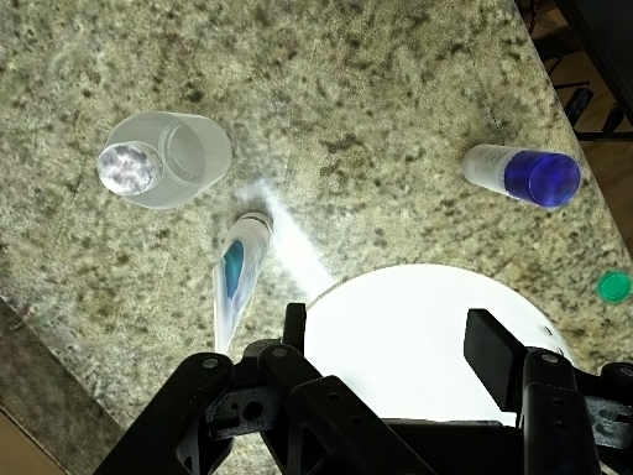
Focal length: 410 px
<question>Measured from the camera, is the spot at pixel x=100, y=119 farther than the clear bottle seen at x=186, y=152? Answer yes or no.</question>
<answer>yes</answer>
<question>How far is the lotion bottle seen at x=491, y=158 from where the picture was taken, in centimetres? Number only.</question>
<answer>32.8</answer>
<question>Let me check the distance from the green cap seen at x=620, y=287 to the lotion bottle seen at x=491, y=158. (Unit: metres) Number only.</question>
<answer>0.227</answer>
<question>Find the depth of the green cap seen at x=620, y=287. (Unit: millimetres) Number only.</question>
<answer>421</answer>
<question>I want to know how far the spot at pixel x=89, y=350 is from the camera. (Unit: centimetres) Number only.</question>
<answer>41.9</answer>
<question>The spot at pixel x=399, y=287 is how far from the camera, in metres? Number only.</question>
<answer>0.545</answer>
